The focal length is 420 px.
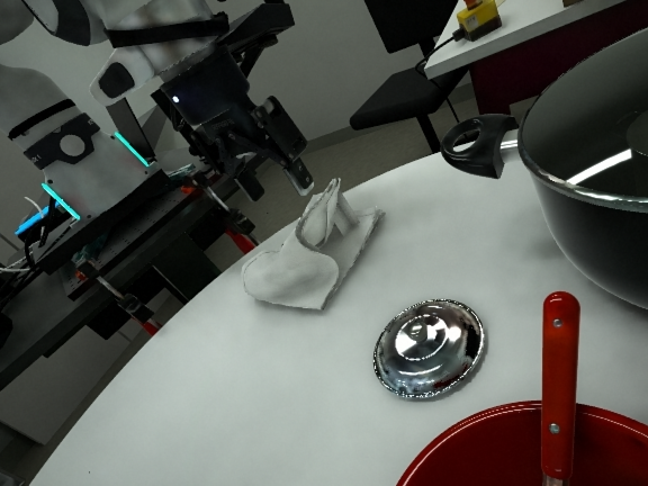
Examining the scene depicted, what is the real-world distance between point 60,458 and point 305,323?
34.1cm

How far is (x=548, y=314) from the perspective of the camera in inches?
8.09

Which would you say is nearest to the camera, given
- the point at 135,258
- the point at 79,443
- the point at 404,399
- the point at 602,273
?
the point at 602,273

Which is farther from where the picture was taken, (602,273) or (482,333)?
(482,333)

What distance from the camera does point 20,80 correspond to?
0.667 m

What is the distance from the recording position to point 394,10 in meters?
1.821

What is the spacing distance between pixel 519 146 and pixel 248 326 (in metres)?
0.367

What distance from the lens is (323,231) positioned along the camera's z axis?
0.530 meters

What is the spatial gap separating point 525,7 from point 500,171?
2.606 feet

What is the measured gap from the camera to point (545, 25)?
795mm

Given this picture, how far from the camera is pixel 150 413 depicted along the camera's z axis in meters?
0.491

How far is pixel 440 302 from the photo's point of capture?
1.189 ft

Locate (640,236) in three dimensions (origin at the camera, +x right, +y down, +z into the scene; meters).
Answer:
(0.171, -0.003, 0.213)

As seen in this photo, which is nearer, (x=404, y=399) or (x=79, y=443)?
(x=404, y=399)

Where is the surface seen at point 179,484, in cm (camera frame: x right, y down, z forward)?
(-12.8, 21.5, 38.4)

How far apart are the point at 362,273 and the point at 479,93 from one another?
2.216ft

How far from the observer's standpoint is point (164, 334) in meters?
0.619
